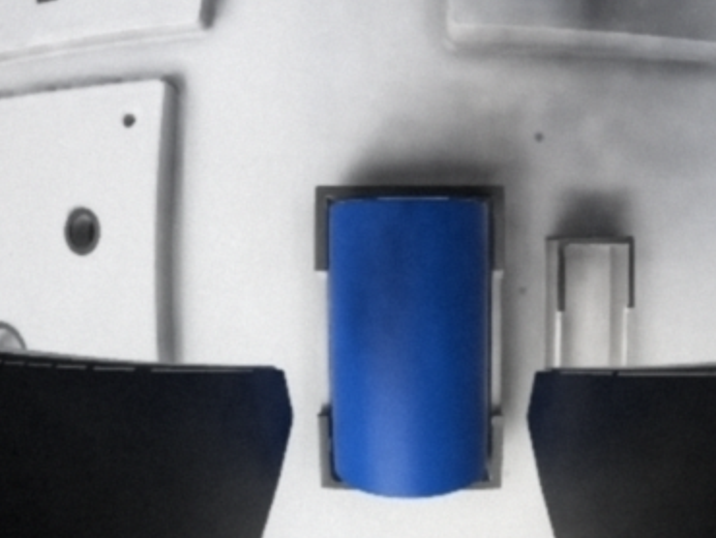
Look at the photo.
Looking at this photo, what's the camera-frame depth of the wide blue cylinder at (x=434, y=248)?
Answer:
94 millimeters.
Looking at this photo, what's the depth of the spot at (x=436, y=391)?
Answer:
95 millimeters.
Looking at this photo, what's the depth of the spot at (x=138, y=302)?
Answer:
127 millimeters.
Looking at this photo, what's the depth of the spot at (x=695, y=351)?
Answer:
119 millimeters.
